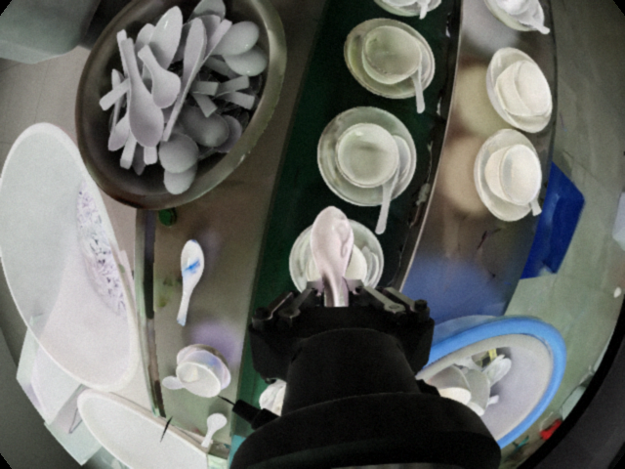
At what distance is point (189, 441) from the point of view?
0.695 metres

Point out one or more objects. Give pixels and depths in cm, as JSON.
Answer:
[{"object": "white spoon", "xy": [339, 230], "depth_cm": 22.2}, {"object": "cup", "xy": [372, 160], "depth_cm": 31.7}]

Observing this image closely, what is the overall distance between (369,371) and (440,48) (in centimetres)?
42.0

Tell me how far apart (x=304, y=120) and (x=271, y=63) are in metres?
0.142

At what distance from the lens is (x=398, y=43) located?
25.8 centimetres

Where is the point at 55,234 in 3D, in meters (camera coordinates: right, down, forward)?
(-1.283, -0.002, 0.863)

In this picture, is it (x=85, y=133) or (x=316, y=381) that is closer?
(x=316, y=381)

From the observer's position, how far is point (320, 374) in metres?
0.069

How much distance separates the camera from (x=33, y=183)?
2.129 ft

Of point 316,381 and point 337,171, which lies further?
point 337,171

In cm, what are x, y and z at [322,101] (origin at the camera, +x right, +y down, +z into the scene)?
(1.3, -17.5, 31.5)

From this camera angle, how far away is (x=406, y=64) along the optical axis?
0.273 m

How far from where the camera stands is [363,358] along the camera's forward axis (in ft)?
0.237

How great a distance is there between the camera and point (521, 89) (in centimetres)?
23.8

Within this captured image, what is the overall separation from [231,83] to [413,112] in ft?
0.773

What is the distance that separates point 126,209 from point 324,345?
76.8 cm

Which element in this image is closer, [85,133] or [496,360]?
[85,133]

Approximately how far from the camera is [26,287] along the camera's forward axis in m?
0.668
